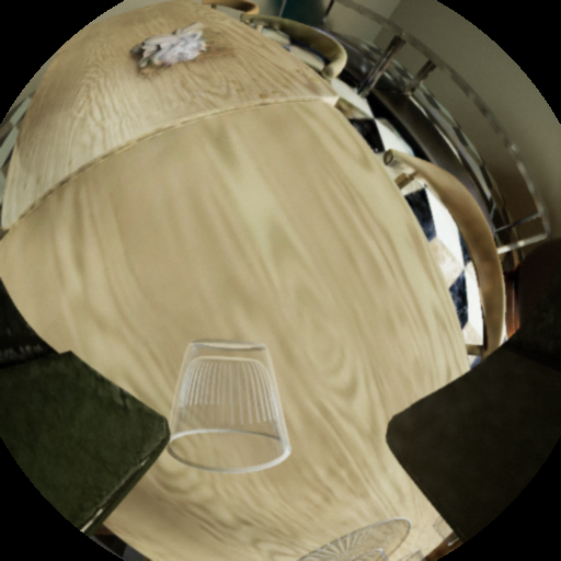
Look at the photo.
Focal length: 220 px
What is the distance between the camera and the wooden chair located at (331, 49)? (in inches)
13.4 inches

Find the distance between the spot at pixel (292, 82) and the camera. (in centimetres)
26.3 centimetres

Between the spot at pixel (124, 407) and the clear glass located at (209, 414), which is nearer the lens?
the spot at pixel (124, 407)

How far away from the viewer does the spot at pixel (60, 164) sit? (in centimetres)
15.5 centimetres

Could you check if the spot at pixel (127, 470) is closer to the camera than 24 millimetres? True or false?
false

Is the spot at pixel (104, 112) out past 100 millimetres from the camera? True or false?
true

